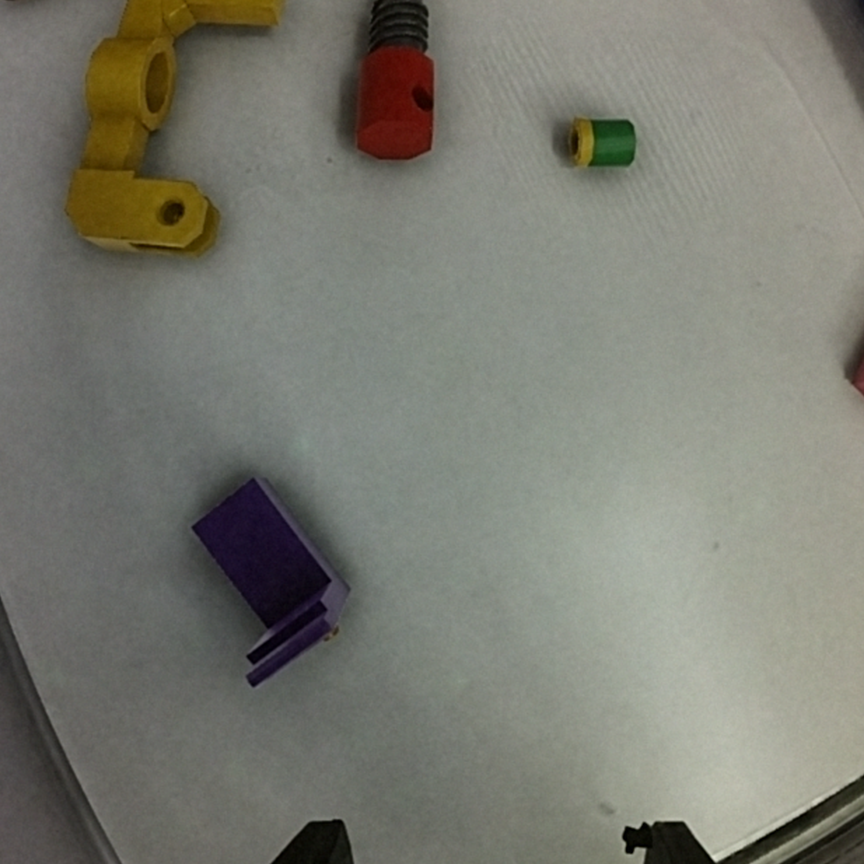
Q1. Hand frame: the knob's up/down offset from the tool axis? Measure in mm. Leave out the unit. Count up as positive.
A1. +106

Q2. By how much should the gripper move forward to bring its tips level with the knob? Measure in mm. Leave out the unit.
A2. 178

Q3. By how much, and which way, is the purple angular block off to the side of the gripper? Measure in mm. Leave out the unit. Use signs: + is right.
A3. -54

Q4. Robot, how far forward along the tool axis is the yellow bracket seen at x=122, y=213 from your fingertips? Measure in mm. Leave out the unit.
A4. 140

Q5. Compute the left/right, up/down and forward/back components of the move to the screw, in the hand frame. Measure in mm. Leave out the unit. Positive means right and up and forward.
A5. [-25, +114, +162]

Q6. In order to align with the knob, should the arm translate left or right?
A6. right

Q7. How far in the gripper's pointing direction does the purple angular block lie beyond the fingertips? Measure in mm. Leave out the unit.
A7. 106

